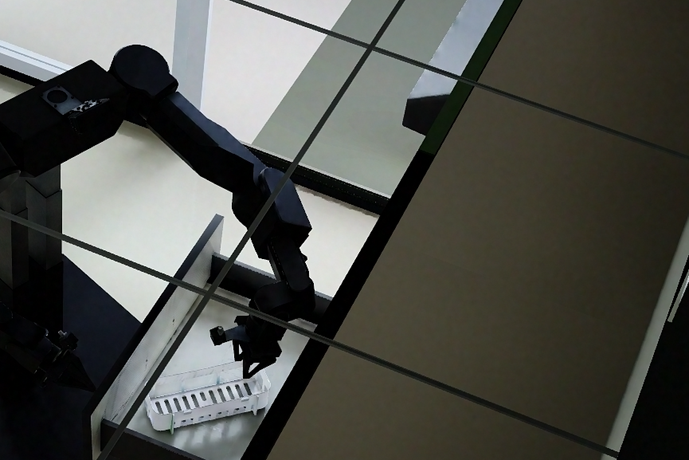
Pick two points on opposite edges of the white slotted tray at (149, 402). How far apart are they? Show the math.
Real size: about 26.5 cm
Edge pixels: (146, 409), (269, 382)
Size in pixels = sqrt((269 - 146)^2 + (409 - 382)^2) = 126 px
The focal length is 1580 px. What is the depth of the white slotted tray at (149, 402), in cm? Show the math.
Depth = focal length * real size / size in pixels = 1580 * 26.5 / 126 = 332.3 cm
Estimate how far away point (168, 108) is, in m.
3.21
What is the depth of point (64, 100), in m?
3.12
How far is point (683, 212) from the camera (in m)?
1.62
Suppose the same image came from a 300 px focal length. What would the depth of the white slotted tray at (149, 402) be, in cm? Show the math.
Depth = focal length * real size / size in pixels = 300 * 26.5 / 126 = 63.1 cm
